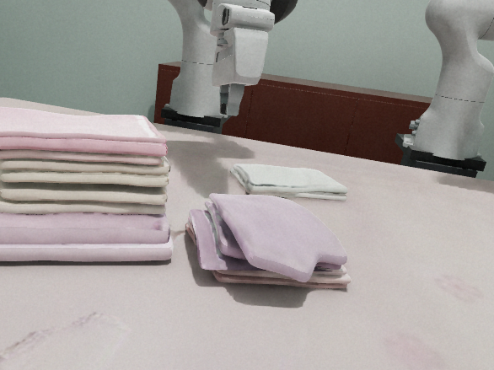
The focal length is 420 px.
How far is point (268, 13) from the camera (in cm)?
57.3
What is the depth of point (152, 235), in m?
0.452
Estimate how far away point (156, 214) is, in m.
0.479
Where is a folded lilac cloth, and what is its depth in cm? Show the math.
Pixel: (225, 227)
Opposite edges: (192, 226), (342, 246)
Span in the image = √((342 − 192)² + (246 − 226)²) = 151 px
Actual span ≈ 16.4 cm
Depth = focal length × actual span ÷ span in the image = 420 × 16.4 ÷ 151 = 45.6 cm
